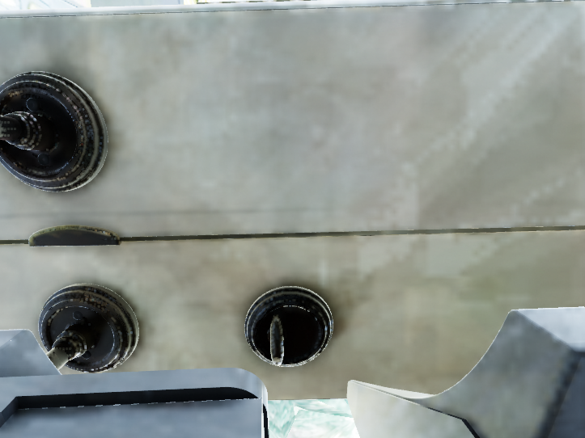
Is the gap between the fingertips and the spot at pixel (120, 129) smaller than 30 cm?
yes

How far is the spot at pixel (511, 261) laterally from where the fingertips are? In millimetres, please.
right 164 mm

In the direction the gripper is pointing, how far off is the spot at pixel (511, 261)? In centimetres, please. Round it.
6 cm

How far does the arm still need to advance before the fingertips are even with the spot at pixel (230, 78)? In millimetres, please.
80 mm

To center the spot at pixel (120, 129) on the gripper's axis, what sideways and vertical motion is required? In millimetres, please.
left 93 mm / up 126 mm

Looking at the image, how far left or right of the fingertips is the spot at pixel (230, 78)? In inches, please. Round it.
left 1 in

